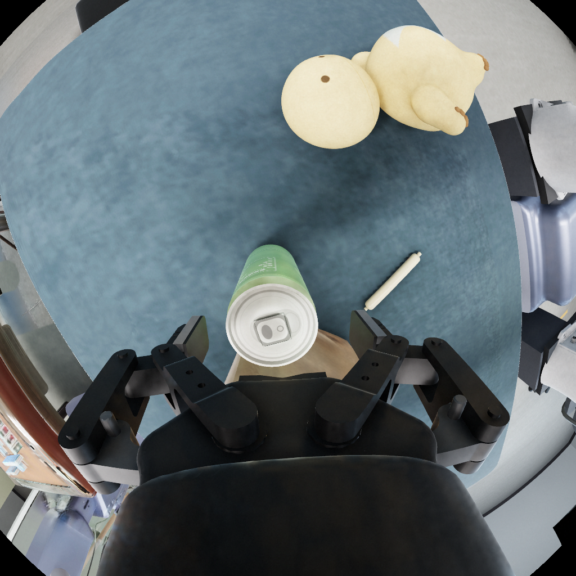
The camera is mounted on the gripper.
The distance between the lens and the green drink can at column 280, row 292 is 0.143m.
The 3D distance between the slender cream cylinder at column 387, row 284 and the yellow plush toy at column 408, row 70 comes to 0.227m.
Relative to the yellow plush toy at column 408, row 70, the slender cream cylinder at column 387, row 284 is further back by 0.144m.
